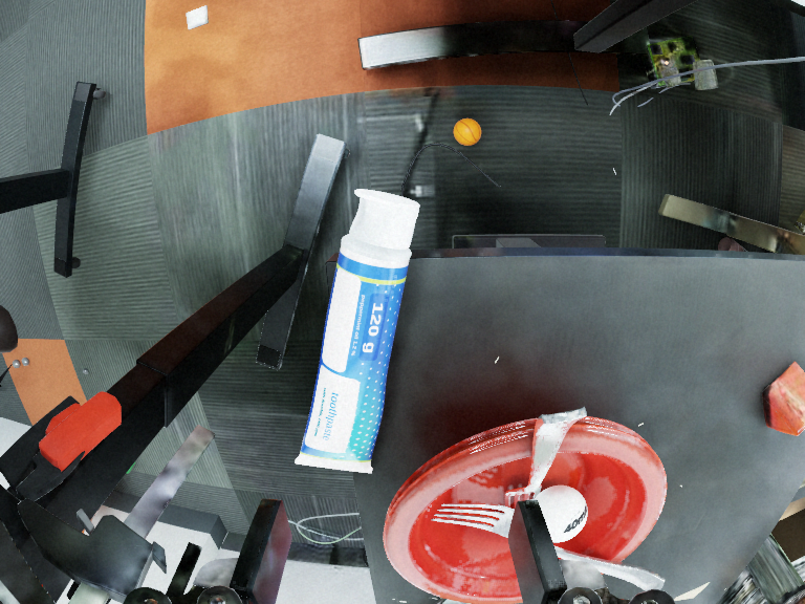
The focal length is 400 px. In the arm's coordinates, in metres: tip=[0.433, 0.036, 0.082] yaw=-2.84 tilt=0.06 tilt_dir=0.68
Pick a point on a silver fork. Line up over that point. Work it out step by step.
Silver fork: at (550, 441)
Spot straight below the gripper: (410, 362)
Gap right in the image ≈ 0.064 m
Gap up in the image ≈ -0.001 m
Image right, in the arm's axes = (cos(yaw), sin(yaw)) = (cos(-2.84), sin(-2.84)) = (-0.955, -0.297)
Image up, in the arm's axes = (-sin(yaw), cos(yaw)) = (0.297, -0.955)
Move = gap right × image right + gap up × image up = 0.064 × (-0.955, -0.297) + (-0.001) × (0.297, -0.955) = (-0.061, -0.018) m
Target = tip + move = (0.433, 0.036) + (-0.061, -0.018) = (0.372, 0.018) m
Length of the move = √((-0.061)² + (-0.018)²) = 0.064 m
Lined up before the move (within 0.02 m)? 0.064 ≥ 0.02, so no
